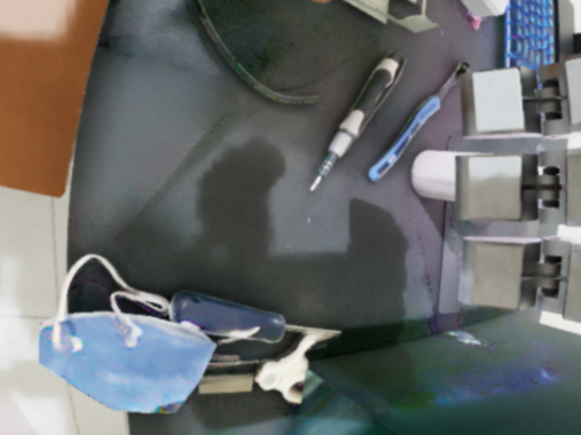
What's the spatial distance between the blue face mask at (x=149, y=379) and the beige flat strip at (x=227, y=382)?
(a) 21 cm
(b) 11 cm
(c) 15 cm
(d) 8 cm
(d)
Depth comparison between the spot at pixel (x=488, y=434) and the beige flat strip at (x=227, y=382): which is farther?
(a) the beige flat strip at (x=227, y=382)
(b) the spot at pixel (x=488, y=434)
(a)
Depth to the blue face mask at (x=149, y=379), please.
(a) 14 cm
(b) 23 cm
(b)
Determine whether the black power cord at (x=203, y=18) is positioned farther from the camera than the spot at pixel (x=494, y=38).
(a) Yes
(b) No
(b)
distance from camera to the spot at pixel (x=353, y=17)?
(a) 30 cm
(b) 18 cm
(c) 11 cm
(a)
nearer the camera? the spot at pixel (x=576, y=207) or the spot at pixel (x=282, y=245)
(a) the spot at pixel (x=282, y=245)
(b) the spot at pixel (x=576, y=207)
(b)
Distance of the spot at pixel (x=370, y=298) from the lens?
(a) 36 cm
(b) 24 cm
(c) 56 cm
(a)
